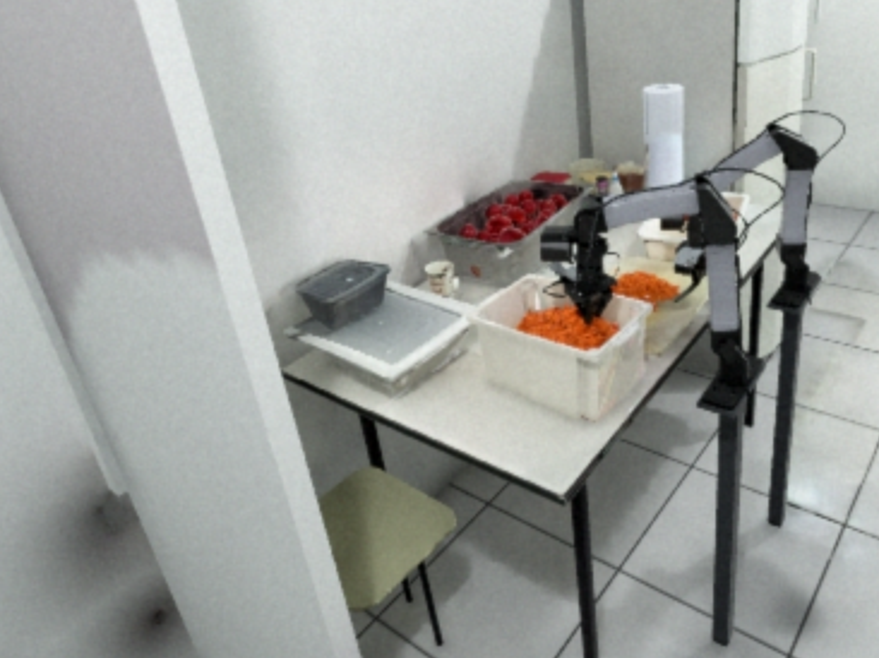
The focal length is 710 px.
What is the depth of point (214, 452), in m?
1.025
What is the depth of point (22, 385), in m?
1.325
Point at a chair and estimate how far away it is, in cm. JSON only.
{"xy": [380, 553], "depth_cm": 167.4}
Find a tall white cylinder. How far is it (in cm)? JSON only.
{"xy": [661, 102], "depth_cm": 227.6}
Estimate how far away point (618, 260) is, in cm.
214.6
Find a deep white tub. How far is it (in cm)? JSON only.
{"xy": [517, 361], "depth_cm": 153.0}
